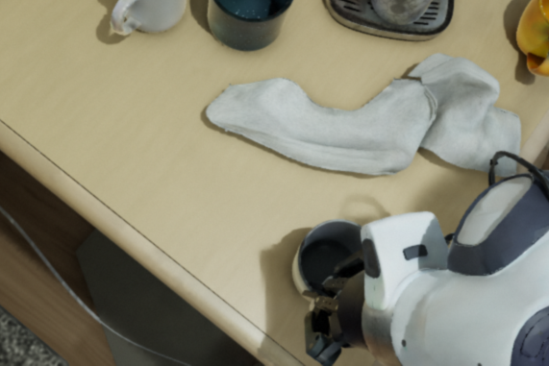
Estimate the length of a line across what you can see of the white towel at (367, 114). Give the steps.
Physical span ≈ 38.1 cm
Endpoints: (207, 118), (511, 111)
Span in the image = √((511 − 207)² + (118 − 111)²) = 304 px
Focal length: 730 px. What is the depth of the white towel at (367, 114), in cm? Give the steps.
Distance = focal length × physical span / span in the image = 730 × 38.1 / 304 = 91.5 cm
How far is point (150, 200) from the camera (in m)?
0.88
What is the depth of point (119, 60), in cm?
93.0
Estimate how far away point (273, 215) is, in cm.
88.1
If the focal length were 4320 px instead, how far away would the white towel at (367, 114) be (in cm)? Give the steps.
Distance = focal length × physical span / span in the image = 4320 × 38.1 / 304 = 541.4 cm
